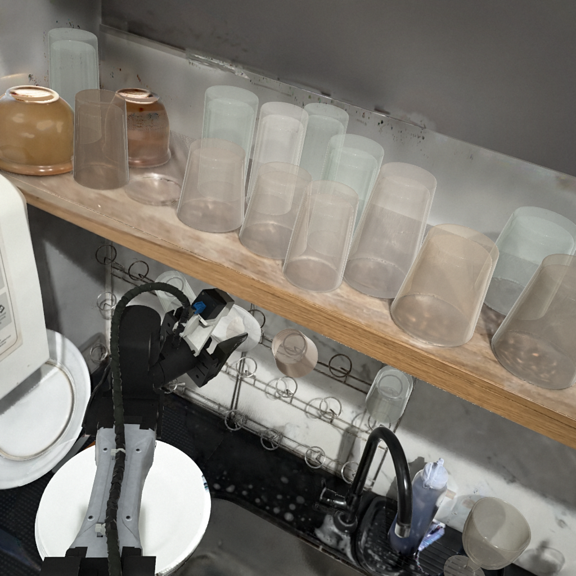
- Please report the distance between the lens and the glass located at column 386, row 404.
- 0.866 m
- Please report the distance between the lens and pixel column 521, row 574.
- 1.052 m
- Please report the distance between the lens and pixel column 46, row 356.
- 0.868 m
- Please report the distance between the lens and pixel column 232, row 562.
- 1.133 m
- Please report the distance between the lens and pixel column 153, row 543.
- 0.934 m
- Please report the distance between the lens and pixel column 65, row 392.
- 1.038 m
- Please verify whether the lens is less than 2 m from pixel column 139, row 152. Reply YES or NO.
- YES
